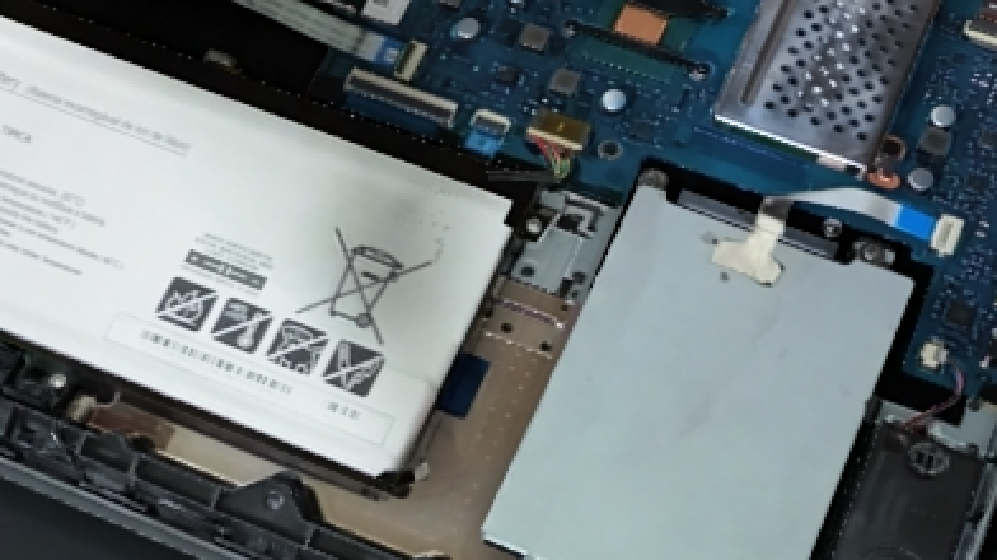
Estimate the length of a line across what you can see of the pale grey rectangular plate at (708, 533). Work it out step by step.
Actual span: about 7.1 cm
Edge pixels: (559, 361), (843, 470)
Span in the image = sqrt((843 - 559)^2 + (470 - 361)^2) = 304 px
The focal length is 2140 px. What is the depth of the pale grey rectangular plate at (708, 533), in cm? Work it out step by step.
Depth = focal length * actual span / span in the image = 2140 * 7.1 / 304 = 50.0 cm
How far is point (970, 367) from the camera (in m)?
0.52
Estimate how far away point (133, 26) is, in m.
0.57
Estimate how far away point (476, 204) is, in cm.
53.4
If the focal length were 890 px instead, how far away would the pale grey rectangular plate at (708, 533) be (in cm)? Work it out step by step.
Depth = focal length * actual span / span in the image = 890 * 7.1 / 304 = 20.8 cm
